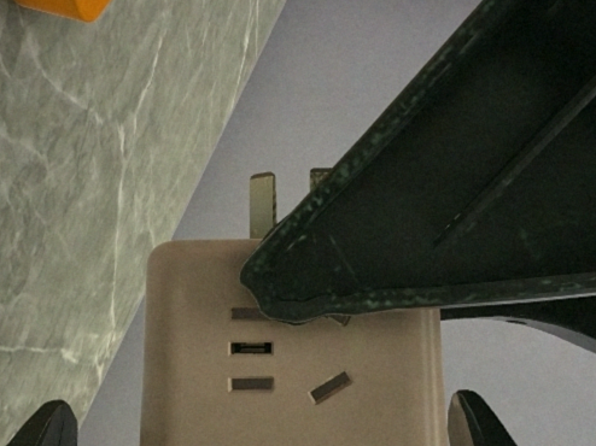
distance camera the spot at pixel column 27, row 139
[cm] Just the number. 25.8
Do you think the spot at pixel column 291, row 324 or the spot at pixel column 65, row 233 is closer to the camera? spot at pixel column 291, row 324
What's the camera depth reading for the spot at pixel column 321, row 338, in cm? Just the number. 10.4
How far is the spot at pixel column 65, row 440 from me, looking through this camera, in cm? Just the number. 12.2
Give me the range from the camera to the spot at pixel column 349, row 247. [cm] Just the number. 10.2
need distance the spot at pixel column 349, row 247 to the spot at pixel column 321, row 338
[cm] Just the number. 1.7
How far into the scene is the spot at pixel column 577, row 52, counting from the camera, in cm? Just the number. 10.9
